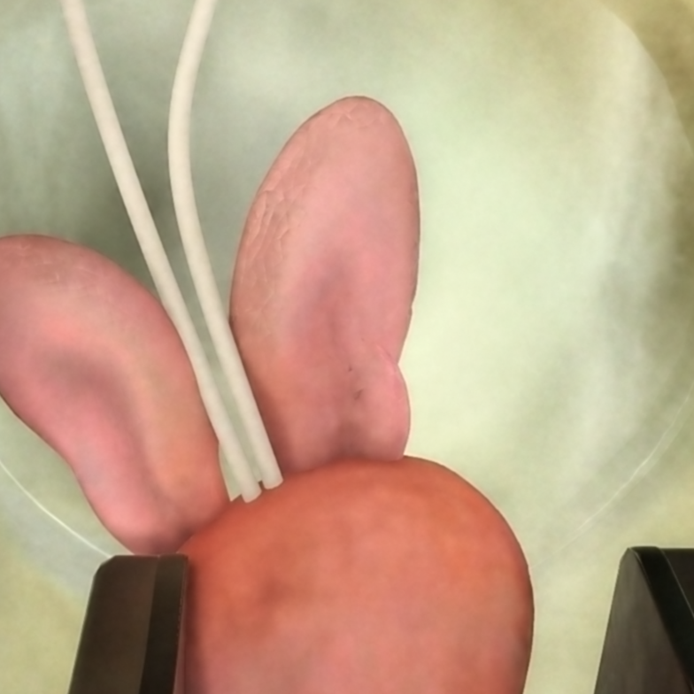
> Which of the spot at (250, 188) and the pink bunny plush toy located at (333, 682) is at the front, depth-wise? Reply in plain English.
The pink bunny plush toy located at (333, 682) is nearer.
> Checking: how far is the spot at (259, 148) from the pink bunny plush toy located at (333, 682)? Reply in plain English.
I get 3.3 in.
> How far does the spot at (259, 148) lie from the point of view of this shot? Reply in plain English.
Roughly 5.4 in.
> Which one is deeper in the image, the spot at (320, 360) or the spot at (435, 451)? Reply in plain English.
The spot at (435, 451) is further.
> Let me know the depth of the spot at (638, 448). Reply in plain English.
Maybe 6.4 in.
> How far is the spot at (435, 451) from the spot at (320, 360)? Reply in plain English.
Approximately 3.3 in.
